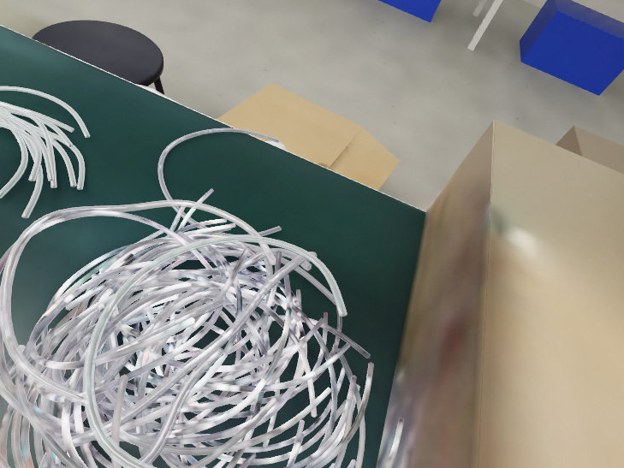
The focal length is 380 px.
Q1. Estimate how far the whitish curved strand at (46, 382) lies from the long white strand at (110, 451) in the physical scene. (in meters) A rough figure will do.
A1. 0.06 m.

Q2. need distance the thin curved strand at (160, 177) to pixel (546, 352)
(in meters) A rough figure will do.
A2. 0.35 m.

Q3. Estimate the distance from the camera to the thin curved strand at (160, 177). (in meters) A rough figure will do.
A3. 0.39 m.

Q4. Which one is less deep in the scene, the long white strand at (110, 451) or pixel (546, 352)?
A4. The long white strand at (110, 451).

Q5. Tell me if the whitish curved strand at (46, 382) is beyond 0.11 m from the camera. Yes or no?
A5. Yes.

